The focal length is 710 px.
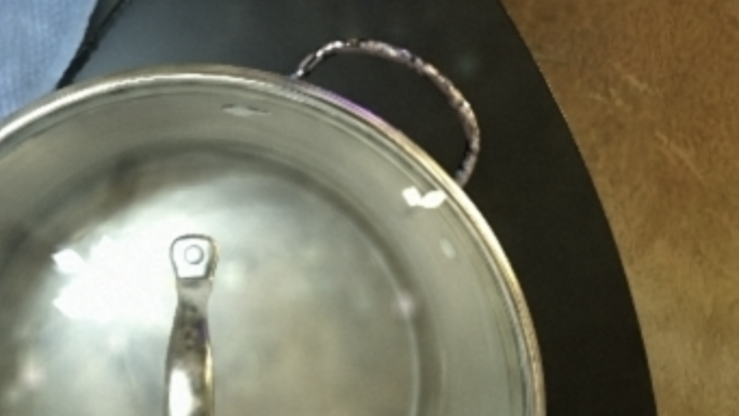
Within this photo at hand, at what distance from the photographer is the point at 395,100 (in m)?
0.388

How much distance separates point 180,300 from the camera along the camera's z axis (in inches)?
8.11

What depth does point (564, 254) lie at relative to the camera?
0.399 m

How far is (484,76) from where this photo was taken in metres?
0.399

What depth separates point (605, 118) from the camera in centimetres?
123.9

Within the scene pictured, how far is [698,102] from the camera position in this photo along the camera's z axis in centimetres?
127.3

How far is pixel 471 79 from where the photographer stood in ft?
1.305

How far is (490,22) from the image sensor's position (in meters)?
0.403

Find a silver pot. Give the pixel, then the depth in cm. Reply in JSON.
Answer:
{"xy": [464, 113], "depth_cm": 29.4}
